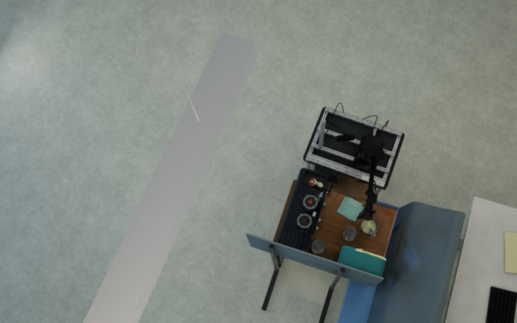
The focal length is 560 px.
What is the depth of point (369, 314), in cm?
307.1
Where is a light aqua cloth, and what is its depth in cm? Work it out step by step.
Location: (347, 206)
Edge pixels: (345, 217), (355, 200)
Size in pixels = sqrt((355 - 345)^2 + (217 - 200)^2) = 20 px
Physical size: about 10.8 cm
Distance from the camera = focal length * physical size / size in pixels = 560 * 10.8 / 20 = 302.4 cm
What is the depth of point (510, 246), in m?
2.912
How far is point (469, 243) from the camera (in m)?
2.937
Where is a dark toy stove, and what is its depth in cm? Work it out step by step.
Location: (304, 201)
Edge pixels: (288, 204), (319, 214)
Size in pixels = sqrt((319 - 288)^2 + (214 - 204)^2) = 33 px
Physical size: about 17.5 cm
Distance from the camera = focal length * physical size / size in pixels = 560 * 17.5 / 33 = 297.0 cm
